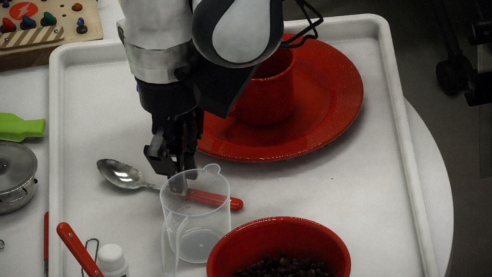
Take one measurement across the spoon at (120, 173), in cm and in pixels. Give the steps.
Actual size ≈ 7.5 cm
Endpoints: (96, 162), (150, 188)
Size in pixels = sqrt((150 - 96)^2 + (188 - 162)^2) = 60 px
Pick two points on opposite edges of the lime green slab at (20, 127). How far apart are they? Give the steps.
Actual size ≈ 2.9 cm
Endpoints: (19, 141), (22, 119)
Size in pixels = sqrt((22 - 19)^2 + (141 - 119)^2) = 22 px
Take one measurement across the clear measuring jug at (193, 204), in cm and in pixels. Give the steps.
Actual size ≈ 11.0 cm
Endpoints: (193, 168), (195, 262)
Size in pixels = sqrt((195 - 193)^2 + (262 - 168)^2) = 94 px
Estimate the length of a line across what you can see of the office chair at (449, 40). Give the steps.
Actual size ≈ 16.4 cm
Endpoints: (444, 3), (457, 88)
Size in pixels = sqrt((457 - 444)^2 + (88 - 3)^2) = 86 px
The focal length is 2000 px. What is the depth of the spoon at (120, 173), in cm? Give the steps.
Distance from the camera = focal length * actual size / size in pixels = 2000 * 7.5 / 60 = 250.0 cm
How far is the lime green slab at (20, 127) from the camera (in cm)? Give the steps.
Distance from the camera = focal length * actual size / size in pixels = 2000 * 2.9 / 22 = 263.6 cm
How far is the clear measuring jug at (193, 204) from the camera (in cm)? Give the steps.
Distance from the camera = focal length * actual size / size in pixels = 2000 * 11.0 / 94 = 234.0 cm
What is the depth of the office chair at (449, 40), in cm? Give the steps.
Distance from the camera = focal length * actual size / size in pixels = 2000 * 16.4 / 86 = 381.4 cm
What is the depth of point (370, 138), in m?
2.501
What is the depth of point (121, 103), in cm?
259.0
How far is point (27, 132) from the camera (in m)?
2.535
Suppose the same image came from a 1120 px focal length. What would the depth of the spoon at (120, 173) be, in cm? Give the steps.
Distance from the camera = focal length * actual size / size in pixels = 1120 * 7.5 / 60 = 140.0 cm
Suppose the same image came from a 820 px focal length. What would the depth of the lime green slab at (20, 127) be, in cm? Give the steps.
Distance from the camera = focal length * actual size / size in pixels = 820 * 2.9 / 22 = 108.1 cm
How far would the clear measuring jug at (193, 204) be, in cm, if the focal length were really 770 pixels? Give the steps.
Distance from the camera = focal length * actual size / size in pixels = 770 * 11.0 / 94 = 90.1 cm
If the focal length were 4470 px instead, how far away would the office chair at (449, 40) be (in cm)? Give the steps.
Distance from the camera = focal length * actual size / size in pixels = 4470 * 16.4 / 86 = 852.4 cm
